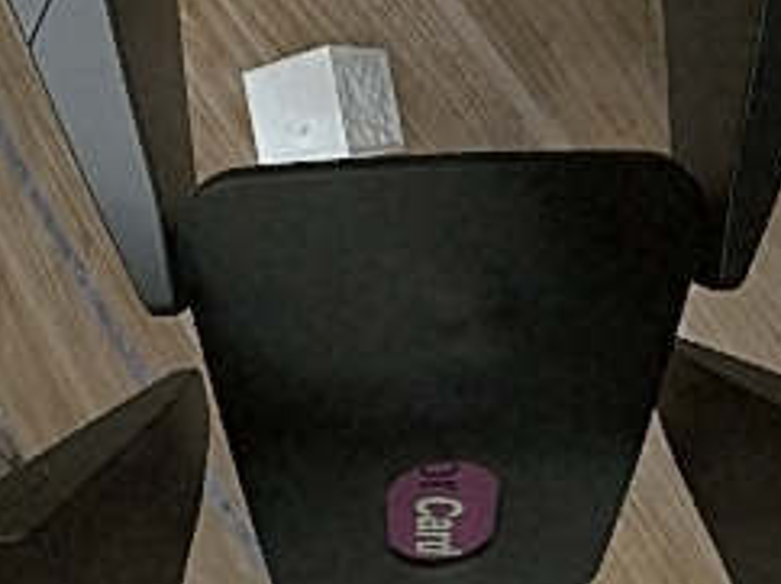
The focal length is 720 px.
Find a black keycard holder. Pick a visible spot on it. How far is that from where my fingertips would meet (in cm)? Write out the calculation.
Where the fingertips would meet: at (433, 385), depth: about 11.2 cm
Black keycard holder: at (446, 301), depth: about 8.7 cm
Forward = object depth - fingertip depth = 8.7 - 11.2 = -2.5 cm
Right of the fingertips: about 0.0 cm
Down from the fingertips: about -1.1 cm
Straight-line distance = sqrt(forward^2 + right^2 + down^2) = sqrt((-2.5)^2 + 0.0^2 + (-1.1)^2) = 2.7 cm
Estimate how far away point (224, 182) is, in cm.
7.5
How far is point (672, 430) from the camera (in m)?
0.103
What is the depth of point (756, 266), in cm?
28.6
